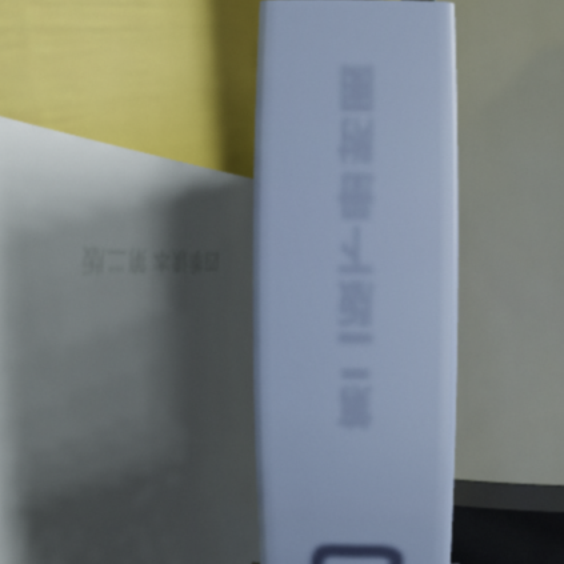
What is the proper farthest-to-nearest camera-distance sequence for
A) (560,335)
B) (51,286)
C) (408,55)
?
(560,335), (51,286), (408,55)

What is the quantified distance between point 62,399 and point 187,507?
3.17 inches

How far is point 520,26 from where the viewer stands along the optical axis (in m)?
0.259

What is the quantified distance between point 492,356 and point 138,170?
7.98 inches

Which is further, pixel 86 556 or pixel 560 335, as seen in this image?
pixel 560 335

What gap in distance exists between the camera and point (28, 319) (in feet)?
0.527

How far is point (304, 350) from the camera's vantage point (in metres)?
0.102

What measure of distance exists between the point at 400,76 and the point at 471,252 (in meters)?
0.219

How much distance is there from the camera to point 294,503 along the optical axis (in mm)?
105

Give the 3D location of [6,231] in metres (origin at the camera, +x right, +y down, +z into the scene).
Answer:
(-0.068, -0.010, 0.151)

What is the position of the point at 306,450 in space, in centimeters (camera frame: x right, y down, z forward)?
(0.3, 2.7, 10.4)

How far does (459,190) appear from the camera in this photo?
0.969 feet

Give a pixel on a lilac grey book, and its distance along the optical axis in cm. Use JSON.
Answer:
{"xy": [324, 247], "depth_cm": 10.0}

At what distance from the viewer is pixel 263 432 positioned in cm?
10.5

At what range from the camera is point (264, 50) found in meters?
0.099

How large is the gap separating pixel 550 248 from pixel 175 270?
0.566ft

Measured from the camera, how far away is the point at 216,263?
0.799 ft

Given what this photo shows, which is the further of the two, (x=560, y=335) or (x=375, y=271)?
(x=560, y=335)
